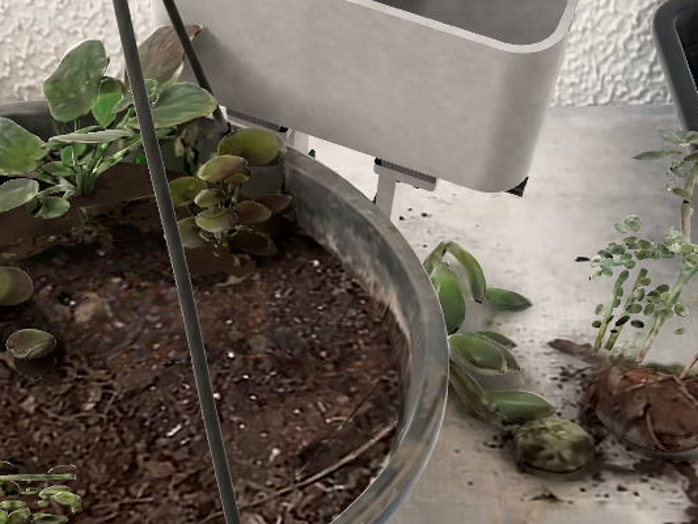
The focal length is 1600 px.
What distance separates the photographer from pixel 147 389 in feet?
1.808

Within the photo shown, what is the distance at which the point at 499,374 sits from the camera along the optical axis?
66.5cm

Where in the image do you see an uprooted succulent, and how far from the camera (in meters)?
[626,398], 0.651 meters

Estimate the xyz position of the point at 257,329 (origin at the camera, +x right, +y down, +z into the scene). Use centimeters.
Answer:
(-3.3, 2.4, 57.6)

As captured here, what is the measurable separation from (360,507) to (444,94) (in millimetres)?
172

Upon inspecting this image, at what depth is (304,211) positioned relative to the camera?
24.20 inches

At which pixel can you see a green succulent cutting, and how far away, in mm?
[571, 446], 650 mm

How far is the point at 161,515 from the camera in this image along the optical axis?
1.700 ft

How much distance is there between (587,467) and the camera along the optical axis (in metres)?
0.655

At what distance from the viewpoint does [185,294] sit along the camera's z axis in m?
0.419

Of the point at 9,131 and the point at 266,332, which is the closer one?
the point at 266,332

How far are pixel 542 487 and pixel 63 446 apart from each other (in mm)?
208

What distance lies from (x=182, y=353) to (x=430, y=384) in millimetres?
93

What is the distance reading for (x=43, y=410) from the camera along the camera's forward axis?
21.59 inches

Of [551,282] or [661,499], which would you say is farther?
[551,282]

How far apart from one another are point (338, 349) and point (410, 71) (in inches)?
4.13

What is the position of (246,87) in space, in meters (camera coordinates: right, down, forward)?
(-0.040, -0.069, 0.629)

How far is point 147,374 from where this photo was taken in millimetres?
556

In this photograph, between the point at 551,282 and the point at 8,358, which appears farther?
the point at 551,282

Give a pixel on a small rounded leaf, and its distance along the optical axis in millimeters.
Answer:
(18, 343), 556 millimeters
